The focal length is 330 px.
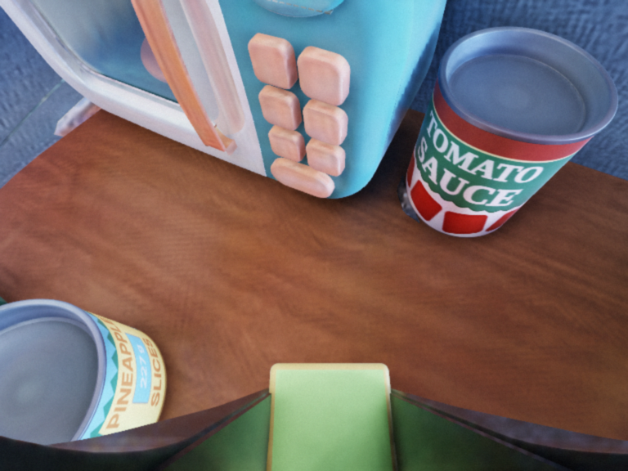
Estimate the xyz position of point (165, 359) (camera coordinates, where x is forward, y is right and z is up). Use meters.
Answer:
(0.169, -0.076, -0.063)

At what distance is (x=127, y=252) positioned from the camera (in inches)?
7.69

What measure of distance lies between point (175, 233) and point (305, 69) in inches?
5.12

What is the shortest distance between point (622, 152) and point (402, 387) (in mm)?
193

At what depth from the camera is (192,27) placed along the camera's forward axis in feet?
0.455

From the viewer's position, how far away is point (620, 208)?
0.651ft

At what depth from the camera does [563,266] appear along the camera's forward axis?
18.4 cm

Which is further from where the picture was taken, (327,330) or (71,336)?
(327,330)

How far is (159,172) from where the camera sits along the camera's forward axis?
220 millimetres

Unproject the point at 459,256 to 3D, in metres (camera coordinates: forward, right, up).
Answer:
(0.188, 0.083, -0.012)

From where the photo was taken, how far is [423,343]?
0.553 ft

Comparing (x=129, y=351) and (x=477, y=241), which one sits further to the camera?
(x=477, y=241)

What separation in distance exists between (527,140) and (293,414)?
0.404 feet

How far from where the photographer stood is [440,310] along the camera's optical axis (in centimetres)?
17.5

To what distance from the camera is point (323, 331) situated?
172mm

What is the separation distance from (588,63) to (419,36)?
80 millimetres

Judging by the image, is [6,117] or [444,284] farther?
[6,117]
